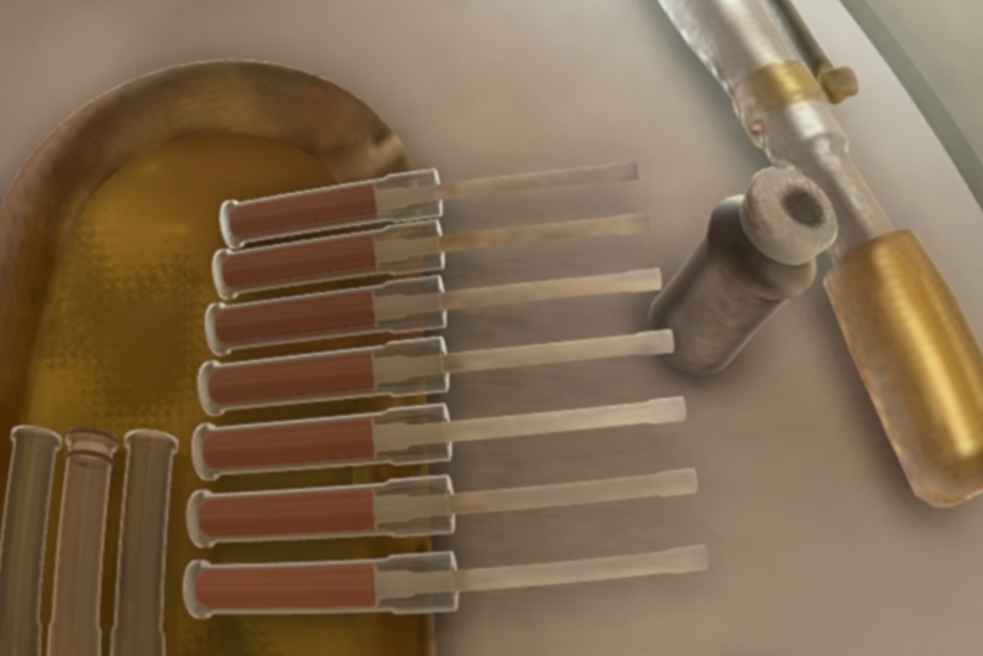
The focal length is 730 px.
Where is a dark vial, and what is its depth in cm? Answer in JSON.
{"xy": [781, 235], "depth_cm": 11.0}
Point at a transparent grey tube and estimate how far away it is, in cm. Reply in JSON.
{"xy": [22, 568], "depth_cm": 10.3}
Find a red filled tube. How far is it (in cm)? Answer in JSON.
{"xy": [299, 580], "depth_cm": 10.6}
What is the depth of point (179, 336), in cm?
13.5
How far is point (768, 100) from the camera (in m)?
0.17
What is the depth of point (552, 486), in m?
0.11
